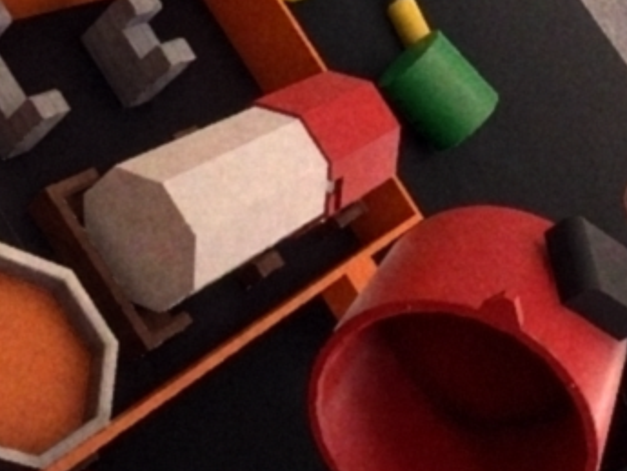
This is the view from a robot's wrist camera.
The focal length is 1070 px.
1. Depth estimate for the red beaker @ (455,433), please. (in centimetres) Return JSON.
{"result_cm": 24.1}
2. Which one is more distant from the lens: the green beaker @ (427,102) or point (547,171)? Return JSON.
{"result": "point (547,171)"}
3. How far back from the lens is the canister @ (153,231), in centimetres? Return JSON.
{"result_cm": 33.4}
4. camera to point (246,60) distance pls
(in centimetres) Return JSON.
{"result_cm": 46.0}
